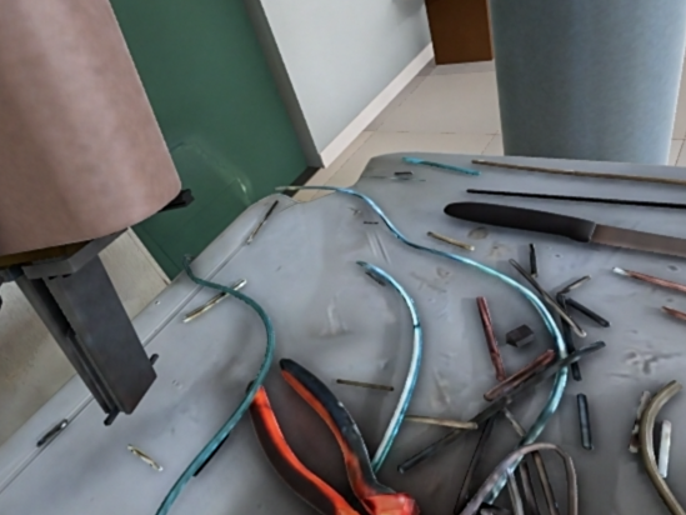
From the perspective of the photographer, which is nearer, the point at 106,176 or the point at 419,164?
the point at 106,176

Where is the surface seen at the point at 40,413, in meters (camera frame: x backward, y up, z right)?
(-0.373, -0.140, -0.279)

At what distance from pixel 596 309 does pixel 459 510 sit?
0.155 meters

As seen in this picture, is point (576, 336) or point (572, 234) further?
point (572, 234)

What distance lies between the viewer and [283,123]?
1.774 meters

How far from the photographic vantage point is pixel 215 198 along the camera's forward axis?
158.1 centimetres

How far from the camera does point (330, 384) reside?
322mm

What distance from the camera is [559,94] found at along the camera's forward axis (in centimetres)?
48.4

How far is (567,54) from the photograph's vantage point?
452mm

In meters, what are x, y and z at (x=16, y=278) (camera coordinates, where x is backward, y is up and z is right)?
(-0.168, -0.008, -0.141)

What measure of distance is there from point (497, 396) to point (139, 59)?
54.22 inches

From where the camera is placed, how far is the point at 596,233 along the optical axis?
1.142ft

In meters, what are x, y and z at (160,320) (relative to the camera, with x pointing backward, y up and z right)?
(-0.419, -0.061, -0.187)

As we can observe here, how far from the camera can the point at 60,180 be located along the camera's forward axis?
0.420 ft

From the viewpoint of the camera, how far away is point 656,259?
0.328 m

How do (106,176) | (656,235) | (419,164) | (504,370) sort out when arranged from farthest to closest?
(419,164) → (656,235) → (504,370) → (106,176)

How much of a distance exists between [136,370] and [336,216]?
0.927 ft

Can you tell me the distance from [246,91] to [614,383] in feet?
5.177

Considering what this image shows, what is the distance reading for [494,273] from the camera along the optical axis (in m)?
0.346

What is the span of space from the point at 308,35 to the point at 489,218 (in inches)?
61.26

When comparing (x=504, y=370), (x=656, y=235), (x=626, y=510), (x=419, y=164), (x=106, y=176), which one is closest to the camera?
(x=106, y=176)

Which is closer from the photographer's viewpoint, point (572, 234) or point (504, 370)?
point (504, 370)

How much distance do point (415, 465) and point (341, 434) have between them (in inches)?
1.73
